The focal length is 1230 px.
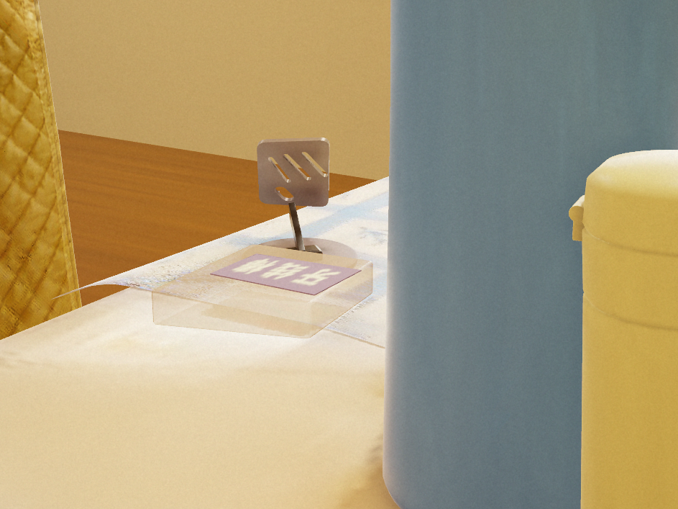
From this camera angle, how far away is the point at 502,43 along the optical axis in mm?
470

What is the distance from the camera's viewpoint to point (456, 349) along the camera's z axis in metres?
0.517

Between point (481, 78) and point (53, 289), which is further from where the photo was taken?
point (53, 289)

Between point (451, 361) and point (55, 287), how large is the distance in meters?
0.883

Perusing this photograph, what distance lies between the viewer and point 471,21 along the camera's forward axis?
472mm

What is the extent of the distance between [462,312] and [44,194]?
0.882 metres

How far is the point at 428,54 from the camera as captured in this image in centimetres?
48.9

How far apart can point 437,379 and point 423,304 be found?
0.108 ft

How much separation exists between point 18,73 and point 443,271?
87.5cm

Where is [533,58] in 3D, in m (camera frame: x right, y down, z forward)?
(0.074, -0.074, 0.469)

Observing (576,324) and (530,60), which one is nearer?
(530,60)

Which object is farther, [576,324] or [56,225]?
[56,225]

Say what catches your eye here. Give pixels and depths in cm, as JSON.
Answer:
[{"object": "metal stand", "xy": [318, 196], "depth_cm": 93.3}, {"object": "clear box", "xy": [249, 280], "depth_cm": 80.0}]

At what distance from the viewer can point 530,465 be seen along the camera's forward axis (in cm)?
52.3

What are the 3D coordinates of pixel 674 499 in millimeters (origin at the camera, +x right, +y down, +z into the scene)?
(113, 82, 416)

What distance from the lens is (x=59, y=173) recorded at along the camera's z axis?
133.0cm

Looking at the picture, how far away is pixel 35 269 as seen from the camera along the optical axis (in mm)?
1306

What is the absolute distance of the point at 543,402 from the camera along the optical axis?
51.3 centimetres
